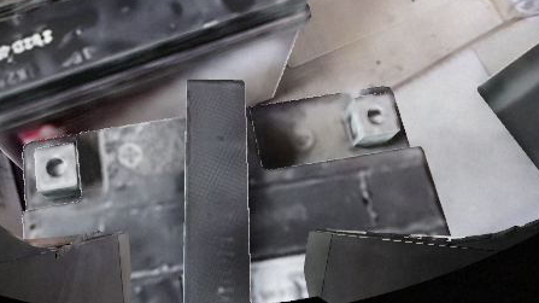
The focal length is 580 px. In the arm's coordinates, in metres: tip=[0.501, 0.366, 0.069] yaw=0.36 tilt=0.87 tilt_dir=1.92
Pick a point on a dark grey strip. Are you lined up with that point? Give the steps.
Dark grey strip: pixel (210, 163)
Going straight down, the gripper lands at: (211, 238)
Offset right in the image ≈ 0.001 m
Offset up in the image ≈ 0.019 m
Image right, in the arm's axes = (cos(yaw), sin(yaw)) = (cos(0.36), sin(0.36)) = (0.936, 0.352)
Image up, in the arm's axes = (-sin(yaw), cos(yaw)) = (-0.352, 0.936)
Move = offset right * image right + offset up * image up = 0.001 * (0.936, 0.352) + 0.019 * (-0.352, 0.936) = (-0.006, 0.018) m
Target = tip + move = (0.501, 0.366) + (-0.006, 0.018) = (0.495, 0.384) m
Length of the move = sqrt((-0.006)^2 + 0.018^2) = 0.019 m
Lined up (within 0.02 m)? 0.019 < 0.02, so yes
